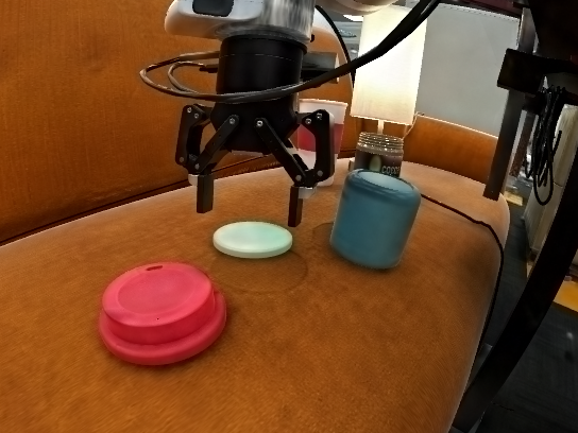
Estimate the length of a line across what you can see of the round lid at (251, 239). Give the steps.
Physical size ≈ 8.2 cm
Opposite edges: (213, 239), (292, 239)
Size in the image = 292 − 213 = 79 px
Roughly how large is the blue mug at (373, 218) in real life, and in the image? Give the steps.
Physical size ≈ 7.9 cm
Opposite edges: (336, 210), (411, 228)
Size in the image = √((411 − 336)² + (228 − 210)²) = 77 px
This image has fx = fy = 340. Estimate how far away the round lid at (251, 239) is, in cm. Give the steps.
Distance = focal length × physical size / size in the image = 340 × 8.2 / 79 = 35.3 cm
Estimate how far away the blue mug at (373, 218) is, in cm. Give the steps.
Distance = focal length × physical size / size in the image = 340 × 7.9 / 77 = 34.9 cm
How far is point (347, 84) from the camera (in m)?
1.06
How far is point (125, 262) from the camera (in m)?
0.30
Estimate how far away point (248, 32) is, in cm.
23.3
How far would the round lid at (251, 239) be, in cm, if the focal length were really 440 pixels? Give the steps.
Distance = focal length × physical size / size in the image = 440 × 8.2 / 79 = 45.7 cm
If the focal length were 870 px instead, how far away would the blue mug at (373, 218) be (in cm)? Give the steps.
Distance = focal length × physical size / size in the image = 870 × 7.9 / 77 = 89.3 cm
